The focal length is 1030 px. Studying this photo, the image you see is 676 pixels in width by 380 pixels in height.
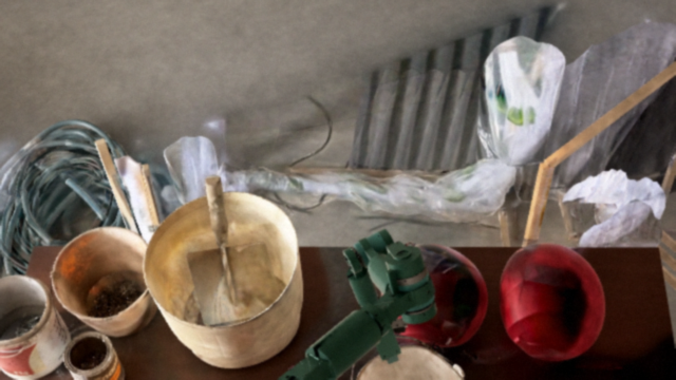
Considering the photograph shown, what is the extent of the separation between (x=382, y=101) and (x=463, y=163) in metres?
0.407

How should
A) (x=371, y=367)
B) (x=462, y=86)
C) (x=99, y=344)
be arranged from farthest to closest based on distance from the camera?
(x=462, y=86) → (x=99, y=344) → (x=371, y=367)

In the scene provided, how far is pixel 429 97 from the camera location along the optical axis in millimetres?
3855

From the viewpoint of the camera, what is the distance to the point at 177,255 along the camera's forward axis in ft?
7.985

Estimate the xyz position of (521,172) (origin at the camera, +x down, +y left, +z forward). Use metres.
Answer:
(-0.059, -0.624, 3.504)

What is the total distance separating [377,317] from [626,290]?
1.020m

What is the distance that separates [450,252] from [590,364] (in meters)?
0.425

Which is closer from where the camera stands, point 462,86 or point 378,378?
point 378,378

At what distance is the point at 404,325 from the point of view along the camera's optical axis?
84.68 inches

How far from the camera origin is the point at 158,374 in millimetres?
2411

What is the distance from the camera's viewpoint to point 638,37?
11.576ft

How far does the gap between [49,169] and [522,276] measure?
2.035m

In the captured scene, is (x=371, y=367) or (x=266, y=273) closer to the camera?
(x=371, y=367)

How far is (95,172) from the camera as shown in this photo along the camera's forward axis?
3.681 metres

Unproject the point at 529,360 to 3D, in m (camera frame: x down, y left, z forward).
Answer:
(0.394, -0.443, 2.380)

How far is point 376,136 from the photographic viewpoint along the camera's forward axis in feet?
12.382

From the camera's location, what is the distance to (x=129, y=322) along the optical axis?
2382 millimetres

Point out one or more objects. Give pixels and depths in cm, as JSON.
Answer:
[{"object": "red helmet", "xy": [549, 317], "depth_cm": 220.0}]
